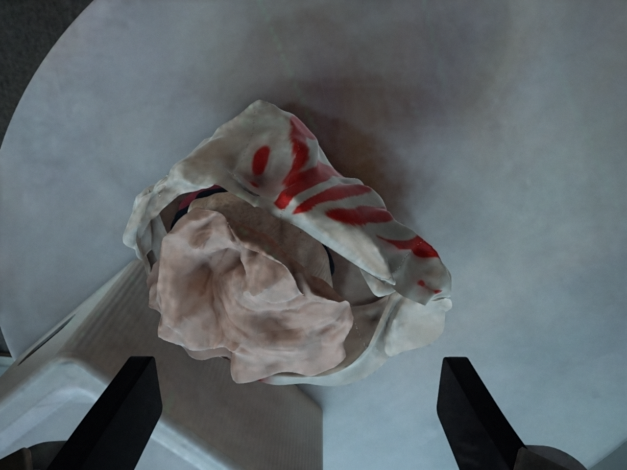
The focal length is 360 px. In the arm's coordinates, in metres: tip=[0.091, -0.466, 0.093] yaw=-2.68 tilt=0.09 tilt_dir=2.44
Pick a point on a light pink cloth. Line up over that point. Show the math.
Light pink cloth: at (204, 294)
Where the gripper would land: (300, 203)
Offset right in the picture ≈ -0.085 m
Offset up in the picture ≈ -0.090 m
Picture right, in the arm's axes = (cos(yaw), sin(yaw)) = (cos(-2.68), sin(-2.68)) = (-0.895, -0.445)
Picture up, in the arm's axes = (-sin(yaw), cos(yaw)) = (0.445, -0.895)
Move = offset right × picture right + offset up × picture up = -0.085 × (-0.895, -0.445) + (-0.090) × (0.445, -0.895) = (0.036, 0.118) m
Goal = tip + move = (0.091, -0.466) + (0.036, 0.118) = (0.127, -0.348) m
Length of the move = √(0.036² + 0.118²) = 0.123 m
Lined up already (within 0.02 m)? 0.123 ≥ 0.02, so no
